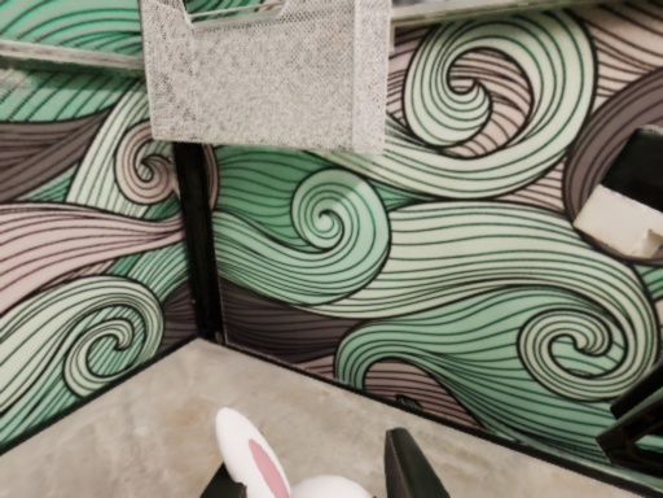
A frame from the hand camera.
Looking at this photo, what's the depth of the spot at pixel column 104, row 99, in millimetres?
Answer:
The camera is 466 millimetres from the spot at pixel column 104, row 99.
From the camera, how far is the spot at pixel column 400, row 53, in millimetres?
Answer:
The camera is 396 millimetres from the spot at pixel column 400, row 53.
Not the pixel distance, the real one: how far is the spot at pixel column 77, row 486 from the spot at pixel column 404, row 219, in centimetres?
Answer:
Roughly 40.3 centimetres.
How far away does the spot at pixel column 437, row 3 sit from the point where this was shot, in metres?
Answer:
The spot at pixel column 437, row 3 sits about 0.340 metres away.
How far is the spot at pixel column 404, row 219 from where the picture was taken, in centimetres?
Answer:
It's about 44.5 centimetres away.
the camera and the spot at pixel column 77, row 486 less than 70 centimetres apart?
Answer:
yes
